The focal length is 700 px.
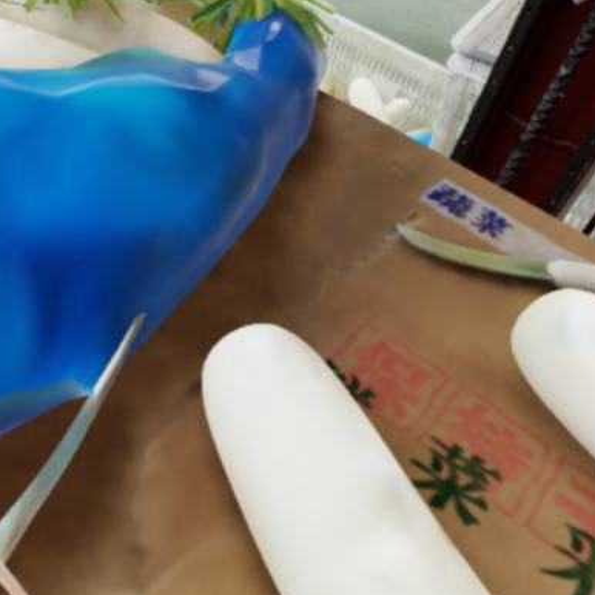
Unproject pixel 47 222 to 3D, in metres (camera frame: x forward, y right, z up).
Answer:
(0.270, -0.101, 0.030)

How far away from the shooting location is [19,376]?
267mm

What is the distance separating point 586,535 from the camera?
334 mm

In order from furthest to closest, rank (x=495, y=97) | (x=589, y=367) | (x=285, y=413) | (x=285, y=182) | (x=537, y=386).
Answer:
(x=495, y=97), (x=285, y=182), (x=537, y=386), (x=589, y=367), (x=285, y=413)

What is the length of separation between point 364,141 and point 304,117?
0.212ft

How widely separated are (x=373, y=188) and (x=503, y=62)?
0.39 m

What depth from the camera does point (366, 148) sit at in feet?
1.61

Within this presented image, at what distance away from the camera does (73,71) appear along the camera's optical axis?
0.30m

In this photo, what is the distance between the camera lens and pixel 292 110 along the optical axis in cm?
41.0

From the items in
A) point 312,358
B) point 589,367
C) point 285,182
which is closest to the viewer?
point 312,358

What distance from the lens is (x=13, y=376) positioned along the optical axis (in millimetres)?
266

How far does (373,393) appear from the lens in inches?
14.08

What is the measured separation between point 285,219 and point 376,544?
23.0 centimetres

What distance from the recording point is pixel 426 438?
348 millimetres

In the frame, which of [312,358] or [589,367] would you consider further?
[589,367]

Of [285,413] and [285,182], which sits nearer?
[285,413]

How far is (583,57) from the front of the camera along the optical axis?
28.90 inches

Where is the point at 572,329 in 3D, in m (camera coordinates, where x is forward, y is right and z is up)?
(0.340, 0.122, -0.014)

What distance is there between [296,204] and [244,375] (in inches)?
7.23

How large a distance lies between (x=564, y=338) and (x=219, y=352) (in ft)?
0.52

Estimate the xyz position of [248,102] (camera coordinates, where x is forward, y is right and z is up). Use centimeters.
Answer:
(34.2, -2.5, 9.6)

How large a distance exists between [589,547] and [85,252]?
254mm
